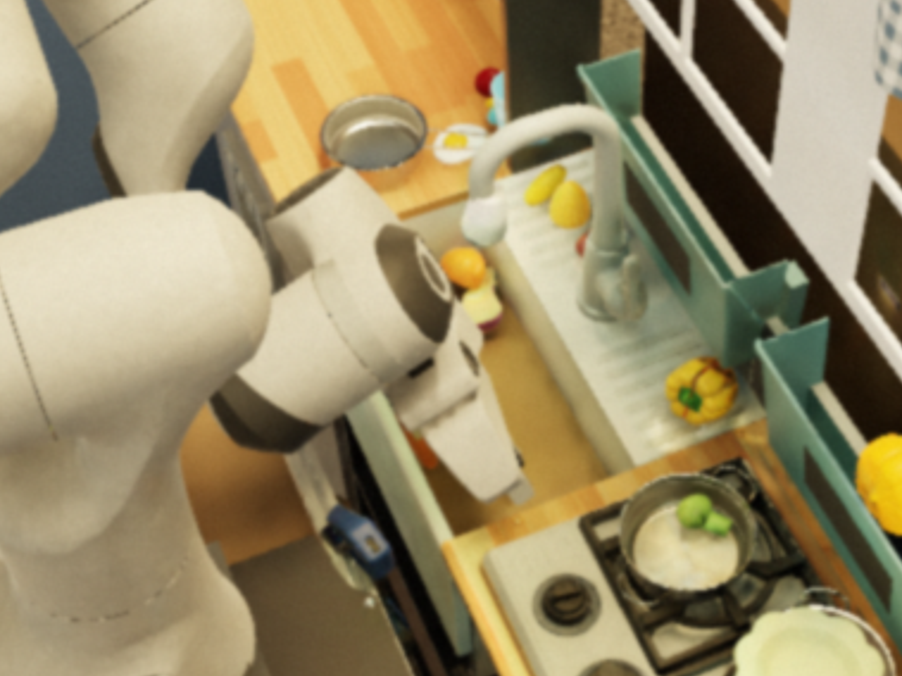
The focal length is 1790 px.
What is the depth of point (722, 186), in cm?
173.5
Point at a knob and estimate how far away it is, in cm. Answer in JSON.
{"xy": [567, 608], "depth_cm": 126.6}
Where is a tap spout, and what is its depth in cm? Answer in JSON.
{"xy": [486, 217], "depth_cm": 131.8}
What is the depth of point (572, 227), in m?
1.531
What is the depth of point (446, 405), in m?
1.278
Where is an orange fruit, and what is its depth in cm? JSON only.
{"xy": [465, 274], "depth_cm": 156.1}
